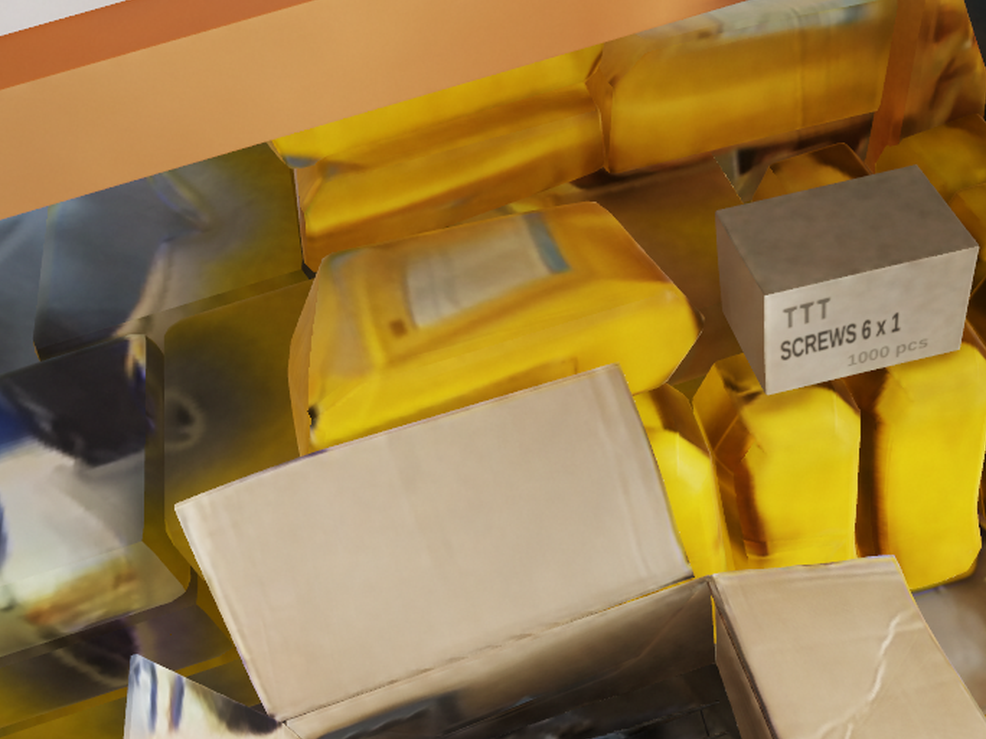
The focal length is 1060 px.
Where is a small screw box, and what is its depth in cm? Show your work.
Position in the image: (911, 280)
Edge pixels: (722, 307), (978, 248)
Size in pixels = √((978 - 722)² + (307 - 248)²) = 263 px
Actual size ≈ 18.8 cm
Depth = focal length · actual size / size in pixels = 1060 · 18.8 / 263 = 75.8 cm
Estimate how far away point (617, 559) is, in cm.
74.4
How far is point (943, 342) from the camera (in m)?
0.77
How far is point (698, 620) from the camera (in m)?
0.80
